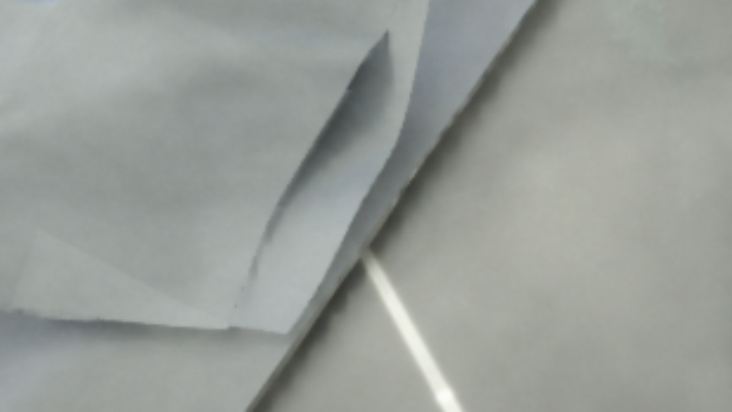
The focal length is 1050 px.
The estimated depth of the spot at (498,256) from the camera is 21.9 centimeters.
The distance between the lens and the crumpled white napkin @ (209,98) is 22.8 centimeters.
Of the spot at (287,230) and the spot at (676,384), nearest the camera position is the spot at (676,384).
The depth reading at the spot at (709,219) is 20.9 centimeters.
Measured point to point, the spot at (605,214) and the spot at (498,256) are 2.5 centimeters apart.
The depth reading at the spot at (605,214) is 21.8 centimeters.
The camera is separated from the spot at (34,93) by 23.5 centimeters.
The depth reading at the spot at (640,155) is 22.8 centimeters.
